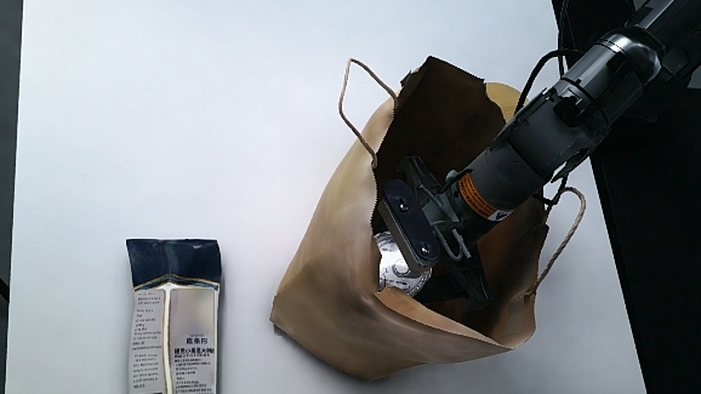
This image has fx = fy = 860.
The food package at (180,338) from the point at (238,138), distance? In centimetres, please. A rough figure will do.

Roughly 26 centimetres

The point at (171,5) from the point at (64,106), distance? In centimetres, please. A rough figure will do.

Roughly 19 centimetres

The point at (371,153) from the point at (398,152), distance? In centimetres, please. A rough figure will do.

Roughly 25 centimetres

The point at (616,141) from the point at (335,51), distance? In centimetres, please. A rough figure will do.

Roughly 40 centimetres

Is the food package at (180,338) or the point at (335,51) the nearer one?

The food package at (180,338)

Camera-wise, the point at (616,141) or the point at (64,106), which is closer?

The point at (64,106)

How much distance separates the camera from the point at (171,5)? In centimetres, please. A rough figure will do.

Roughly 107 centimetres

